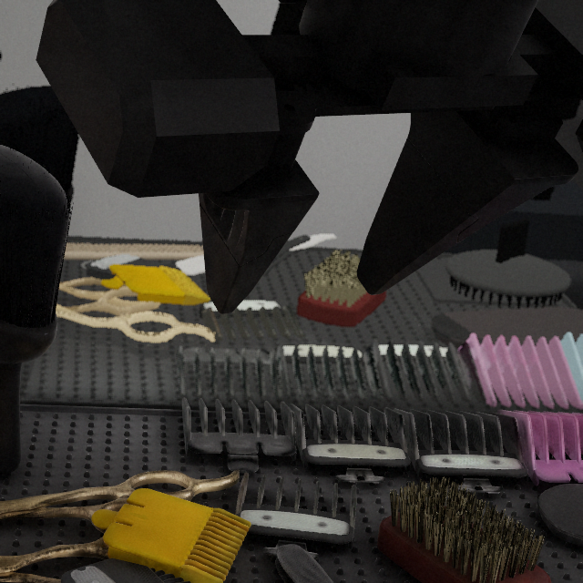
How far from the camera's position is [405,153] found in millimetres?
420

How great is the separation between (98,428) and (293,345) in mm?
98

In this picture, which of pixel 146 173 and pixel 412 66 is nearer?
pixel 146 173

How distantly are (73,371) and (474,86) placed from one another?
32.1cm

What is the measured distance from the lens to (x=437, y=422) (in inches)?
24.14

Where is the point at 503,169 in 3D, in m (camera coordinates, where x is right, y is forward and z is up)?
(0.061, 0.387, 0.035)

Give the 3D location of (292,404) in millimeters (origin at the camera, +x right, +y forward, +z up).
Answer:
(1, 637, -54)

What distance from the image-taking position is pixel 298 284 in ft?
2.024

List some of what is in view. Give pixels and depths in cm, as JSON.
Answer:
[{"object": "gold scissors", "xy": [113, 493], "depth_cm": 53.5}, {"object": "reddish-brown bristle brush", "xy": [425, 529], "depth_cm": 50.2}, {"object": "yellow clipper guard", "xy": [168, 517], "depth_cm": 50.0}, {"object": "black clipper guard", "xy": [494, 432], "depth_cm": 60.6}]

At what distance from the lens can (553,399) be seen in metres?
0.653

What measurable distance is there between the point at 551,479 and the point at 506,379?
0.257 feet

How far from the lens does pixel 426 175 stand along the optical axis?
16.23 inches

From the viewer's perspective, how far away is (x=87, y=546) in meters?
0.495

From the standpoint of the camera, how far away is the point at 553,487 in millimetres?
572

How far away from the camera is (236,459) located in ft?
1.891

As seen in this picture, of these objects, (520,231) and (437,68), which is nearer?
(437,68)

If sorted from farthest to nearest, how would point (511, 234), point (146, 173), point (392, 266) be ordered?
point (511, 234), point (392, 266), point (146, 173)

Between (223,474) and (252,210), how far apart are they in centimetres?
25.4
